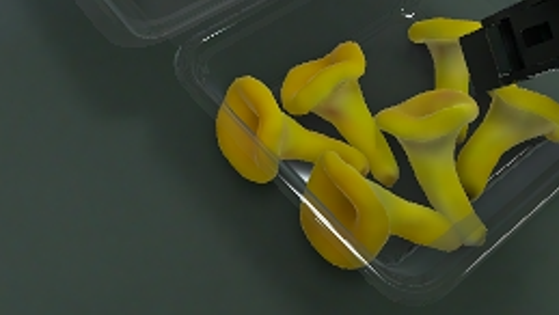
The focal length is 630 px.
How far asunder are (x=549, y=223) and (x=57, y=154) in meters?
0.208

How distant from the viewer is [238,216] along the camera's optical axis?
0.252 meters

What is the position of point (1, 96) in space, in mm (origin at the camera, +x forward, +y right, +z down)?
(255, -115, -25)

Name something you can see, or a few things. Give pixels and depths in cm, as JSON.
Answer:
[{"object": "yellow mushroom", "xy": [432, 147], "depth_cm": 25.2}]

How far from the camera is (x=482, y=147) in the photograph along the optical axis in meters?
0.270

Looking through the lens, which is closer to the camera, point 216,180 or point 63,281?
point 63,281

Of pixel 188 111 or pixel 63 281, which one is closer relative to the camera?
pixel 63 281

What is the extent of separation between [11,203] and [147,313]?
67 mm

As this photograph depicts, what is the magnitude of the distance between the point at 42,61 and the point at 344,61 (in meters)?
0.128

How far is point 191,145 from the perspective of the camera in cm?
26.1

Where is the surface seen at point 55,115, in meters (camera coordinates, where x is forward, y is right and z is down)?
(0.256, -0.093, -0.017)

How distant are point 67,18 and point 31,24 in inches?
0.63

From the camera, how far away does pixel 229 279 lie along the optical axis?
0.241 meters

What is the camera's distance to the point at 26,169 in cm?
24.4

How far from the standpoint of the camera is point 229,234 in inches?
9.79

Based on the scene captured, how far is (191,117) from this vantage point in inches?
10.51

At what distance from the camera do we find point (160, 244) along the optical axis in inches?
9.52
